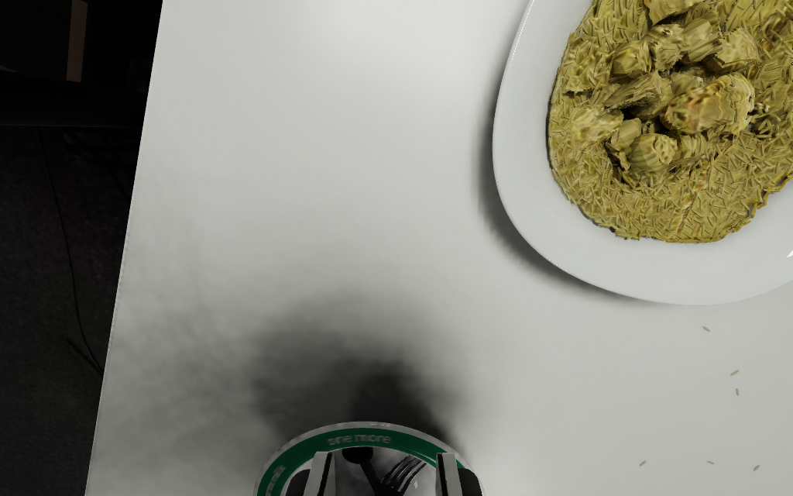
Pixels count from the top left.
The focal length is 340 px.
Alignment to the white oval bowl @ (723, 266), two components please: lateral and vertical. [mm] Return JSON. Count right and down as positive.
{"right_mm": 191, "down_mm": -62}
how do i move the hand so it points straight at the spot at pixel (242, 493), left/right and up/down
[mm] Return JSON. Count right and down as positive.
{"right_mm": -135, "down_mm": 165}
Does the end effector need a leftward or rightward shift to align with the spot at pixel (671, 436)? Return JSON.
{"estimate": "right"}
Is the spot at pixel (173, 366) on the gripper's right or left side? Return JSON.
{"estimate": "left"}
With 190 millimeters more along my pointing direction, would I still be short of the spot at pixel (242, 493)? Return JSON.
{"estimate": false}
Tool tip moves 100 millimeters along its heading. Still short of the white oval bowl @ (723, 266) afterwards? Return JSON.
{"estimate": false}
